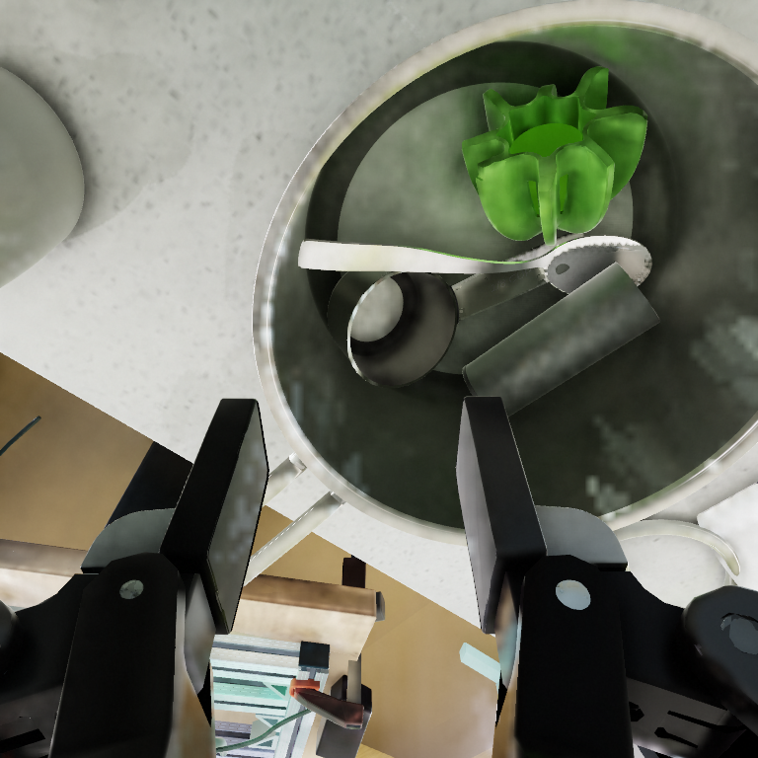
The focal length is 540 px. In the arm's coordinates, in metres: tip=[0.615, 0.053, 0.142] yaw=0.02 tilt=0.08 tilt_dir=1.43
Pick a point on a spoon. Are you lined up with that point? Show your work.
Spoon: pixel (584, 265)
Where the gripper would land: (366, 270)
Gap right in the picture ≈ 0.098 m
Gap up in the picture ≈ -0.015 m
Picture right, in the arm's axes = (cos(yaw), sin(yaw)) = (cos(0.02), sin(0.02)) = (1.000, 0.020)
Picture up, in the arm's axes = (-sin(yaw), cos(yaw)) = (-0.020, 1.000)
Move = gap right × picture right + gap up × picture up = 0.098 × (1.000, 0.020) + (-0.015) × (-0.020, 1.000) = (0.098, -0.013) m
Goal = tip + move = (0.615, 0.053) + (0.098, -0.013) = (0.713, 0.040) m
Distance to move = √(0.098² + (-0.013)²) = 0.099 m
Lined up (within 0.02 m)? 0.099 ≥ 0.02, so no
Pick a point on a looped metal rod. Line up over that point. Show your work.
Looped metal rod: pixel (644, 530)
Where the gripper would land: (366, 270)
Gap right in the picture ≈ 0.171 m
Gap up in the picture ≈ -0.189 m
Picture right, in the arm's axes = (cos(yaw), sin(yaw)) = (cos(0.02), sin(0.02)) = (1.000, 0.020)
Picture up, in the arm's axes = (-sin(yaw), cos(yaw)) = (-0.020, 1.000)
Move = gap right × picture right + gap up × picture up = 0.171 × (1.000, 0.020) + (-0.189) × (-0.020, 1.000) = (0.175, -0.186) m
Goal = tip + move = (0.615, 0.053) + (0.175, -0.186) = (0.790, -0.133) m
Distance to move = √(0.175² + (-0.186)²) = 0.255 m
Lined up already (within 0.02 m)? 0.255 ≥ 0.02, so no
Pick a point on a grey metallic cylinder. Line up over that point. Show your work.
Grey metallic cylinder: pixel (538, 366)
Where the gripper would land: (366, 270)
Gap right in the picture ≈ 0.073 m
Gap up in the picture ≈ -0.049 m
Picture right, in the arm's axes = (cos(yaw), sin(yaw)) = (cos(0.02), sin(0.02)) = (1.000, 0.020)
Picture up, in the arm's axes = (-sin(yaw), cos(yaw)) = (-0.020, 1.000)
Move = gap right × picture right + gap up × picture up = 0.073 × (1.000, 0.020) + (-0.049) × (-0.020, 1.000) = (0.074, -0.048) m
Goal = tip + move = (0.615, 0.053) + (0.074, -0.048) = (0.689, 0.005) m
Distance to move = √(0.074² + (-0.048)²) = 0.088 m
Lined up already (within 0.02 m)? 0.088 ≥ 0.02, so no
